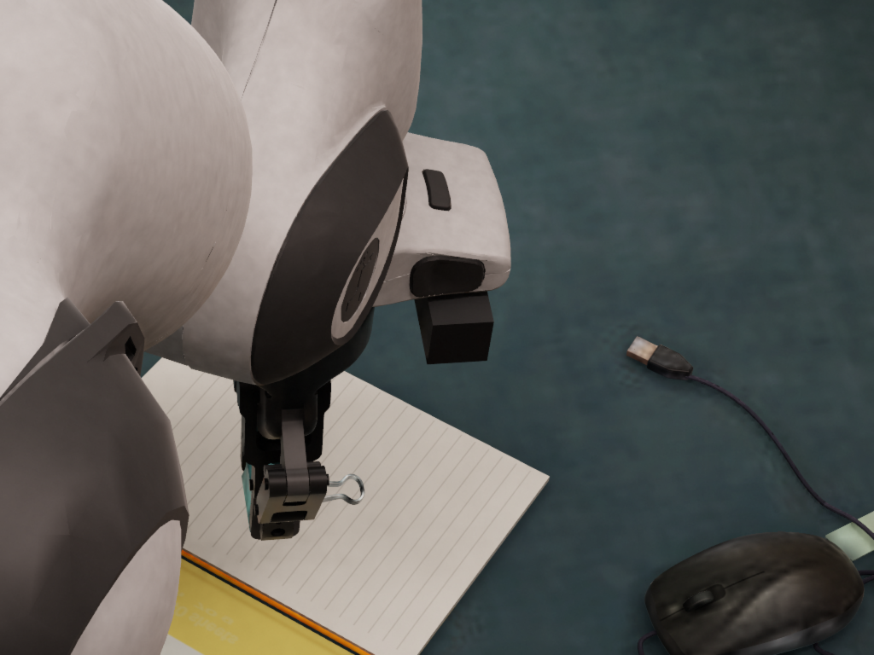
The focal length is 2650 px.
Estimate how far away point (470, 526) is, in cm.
131.4
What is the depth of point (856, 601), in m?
1.289
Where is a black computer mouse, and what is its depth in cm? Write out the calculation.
Location: (818, 582)
Endpoints: (652, 624), (856, 568)
Apparent size = √((856 - 652)² + (624 - 568)²) = 212 px
Actual size ≈ 10.7 cm
Depth = focal length · actual size / apparent size = 2650 · 10.7 / 212 = 133.7 cm
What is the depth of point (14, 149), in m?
0.587
